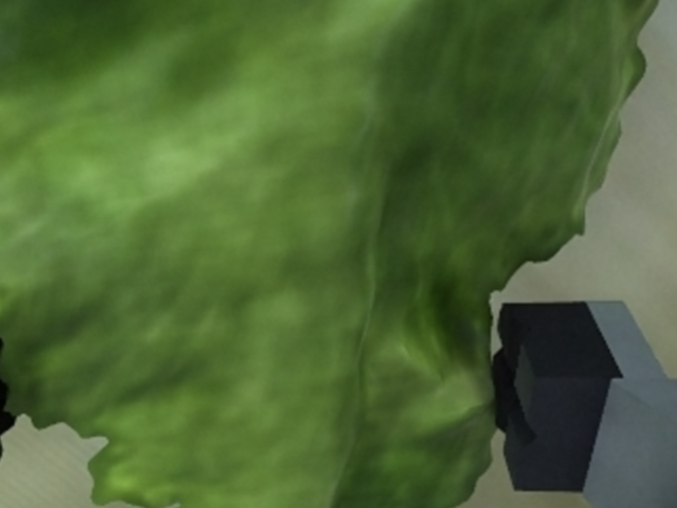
Give me the depth of point 268,325. About 90 millimetres.
What's the depth to point 592,99? 96 millimetres.
How long would a straight line from point 370,153 to point 402,88 be? It's about 6 millimetres.
I want to know how far point 402,88 is from the camera. Its depth is about 76 millimetres.
